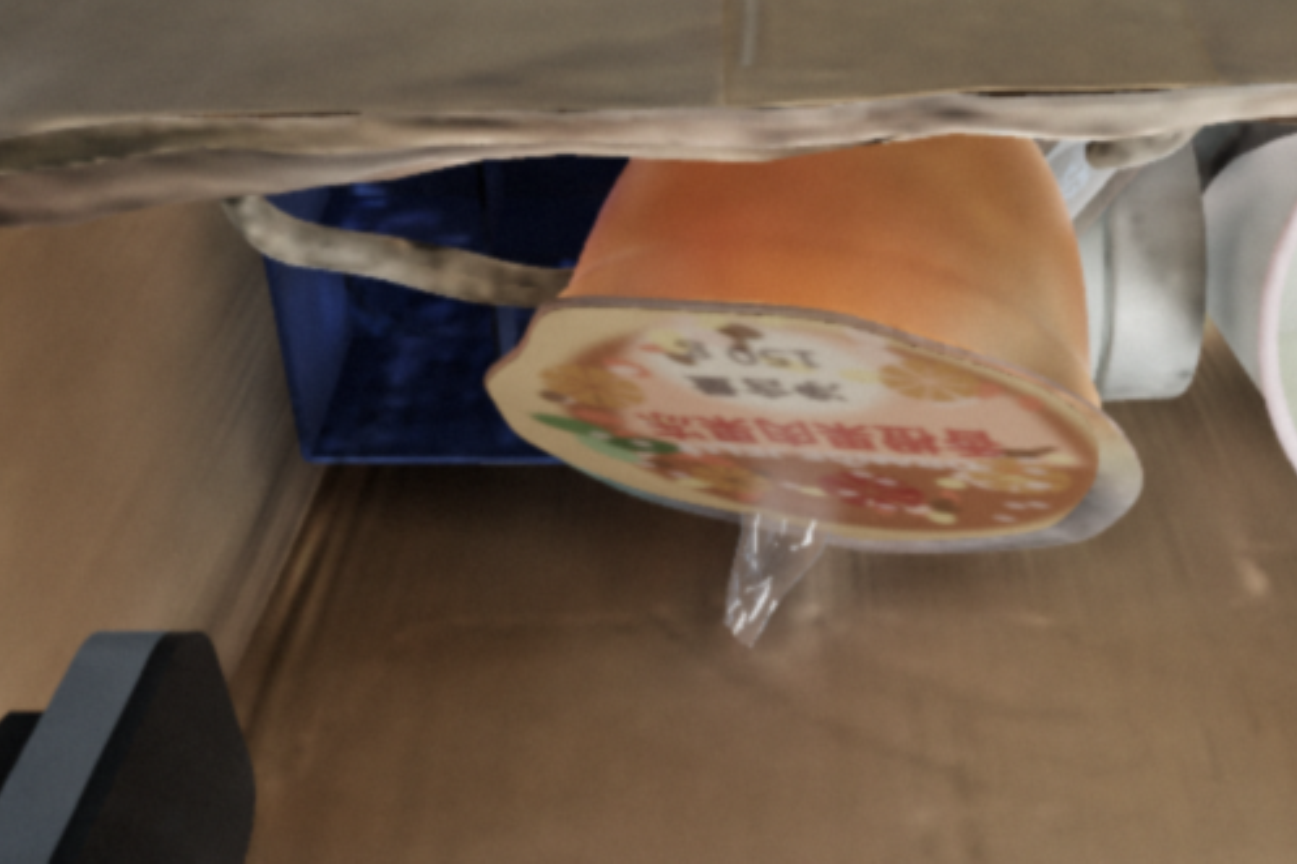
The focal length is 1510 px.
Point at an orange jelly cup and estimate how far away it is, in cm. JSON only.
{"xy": [820, 379], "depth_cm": 18.3}
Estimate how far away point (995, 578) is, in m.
0.255
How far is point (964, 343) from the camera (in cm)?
17.0
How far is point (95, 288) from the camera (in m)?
0.182
